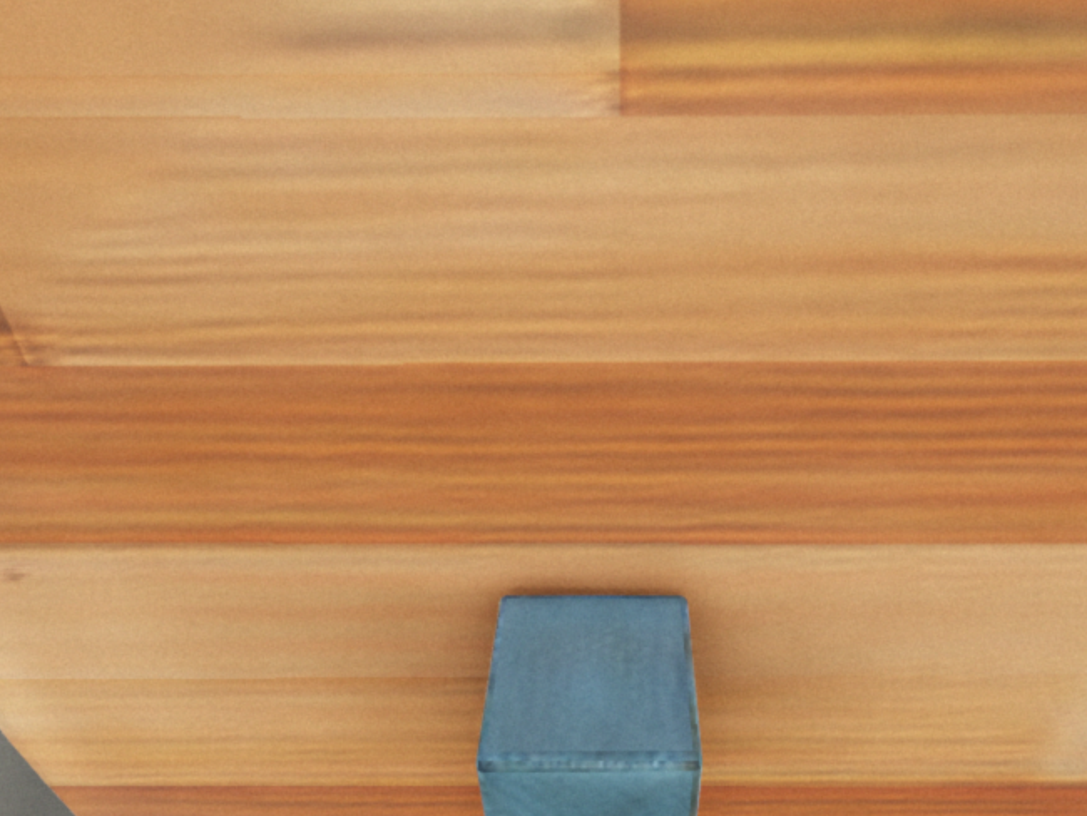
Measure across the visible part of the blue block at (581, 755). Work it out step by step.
Physical span ≈ 2.8 cm
Endpoints: (477, 755), (701, 755)
Span in pixels = 701 − 477 = 224 px
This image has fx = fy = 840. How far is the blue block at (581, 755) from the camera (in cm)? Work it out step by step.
Depth = focal length × physical span ÷ span in pixels = 840 × 2.8 ÷ 224 = 10.5 cm
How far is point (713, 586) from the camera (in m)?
0.127
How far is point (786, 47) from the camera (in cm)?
8.4
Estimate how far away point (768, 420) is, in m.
0.110
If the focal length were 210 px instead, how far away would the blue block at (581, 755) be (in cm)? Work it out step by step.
Depth = focal length × physical span ÷ span in pixels = 210 × 2.8 ÷ 224 = 2.6 cm
